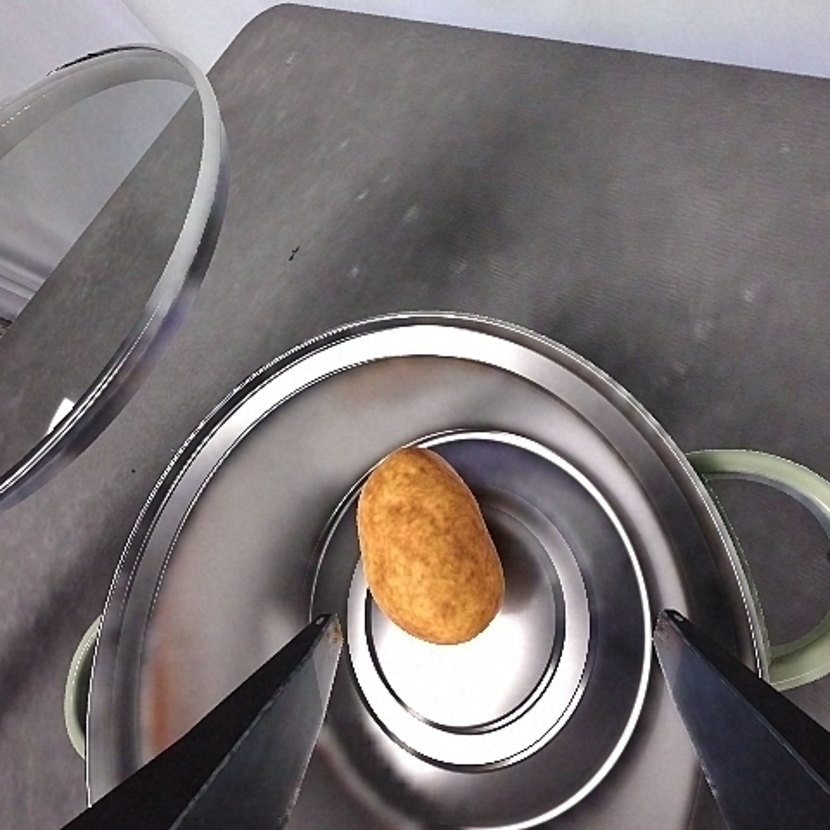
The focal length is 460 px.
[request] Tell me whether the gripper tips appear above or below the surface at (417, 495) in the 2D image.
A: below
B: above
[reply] A
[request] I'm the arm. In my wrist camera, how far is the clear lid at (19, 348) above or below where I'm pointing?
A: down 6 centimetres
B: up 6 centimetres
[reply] B
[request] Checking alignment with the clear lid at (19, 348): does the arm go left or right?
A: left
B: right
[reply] A
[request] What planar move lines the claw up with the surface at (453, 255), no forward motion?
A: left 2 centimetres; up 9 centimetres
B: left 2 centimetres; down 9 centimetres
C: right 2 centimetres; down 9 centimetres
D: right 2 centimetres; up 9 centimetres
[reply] A
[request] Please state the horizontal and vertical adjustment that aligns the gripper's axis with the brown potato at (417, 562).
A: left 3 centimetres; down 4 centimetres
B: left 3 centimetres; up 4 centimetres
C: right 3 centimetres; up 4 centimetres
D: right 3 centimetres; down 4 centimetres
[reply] A
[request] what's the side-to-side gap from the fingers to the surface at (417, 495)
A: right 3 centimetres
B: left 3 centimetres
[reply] B
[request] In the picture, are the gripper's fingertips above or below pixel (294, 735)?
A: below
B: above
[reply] B
